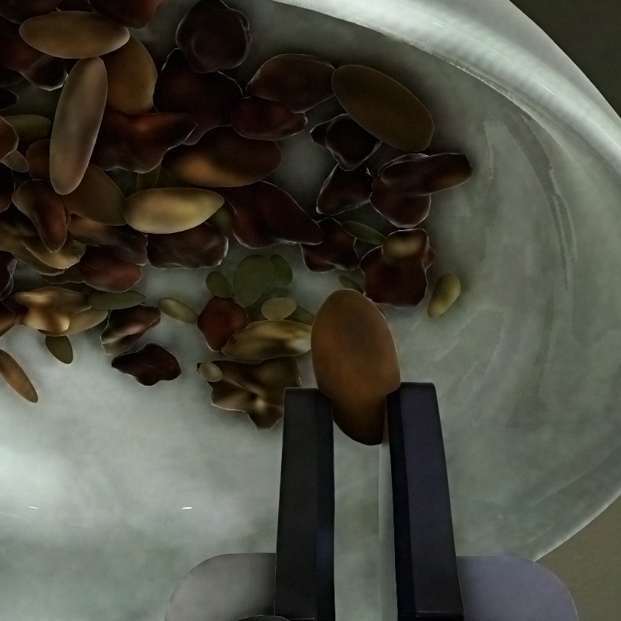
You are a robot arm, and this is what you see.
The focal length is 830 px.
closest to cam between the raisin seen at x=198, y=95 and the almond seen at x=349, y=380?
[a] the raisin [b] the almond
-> b
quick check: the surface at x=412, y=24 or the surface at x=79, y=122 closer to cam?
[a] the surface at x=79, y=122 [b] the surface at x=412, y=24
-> b
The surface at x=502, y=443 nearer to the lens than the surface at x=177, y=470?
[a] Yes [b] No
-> a
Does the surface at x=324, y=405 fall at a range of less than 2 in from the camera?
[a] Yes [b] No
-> b
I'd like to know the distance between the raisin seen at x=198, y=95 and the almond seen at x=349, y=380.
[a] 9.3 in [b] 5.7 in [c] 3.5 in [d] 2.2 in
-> d
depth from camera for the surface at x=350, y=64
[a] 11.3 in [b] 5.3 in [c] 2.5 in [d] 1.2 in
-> b
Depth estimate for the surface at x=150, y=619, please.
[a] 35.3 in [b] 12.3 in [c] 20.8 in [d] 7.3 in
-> d
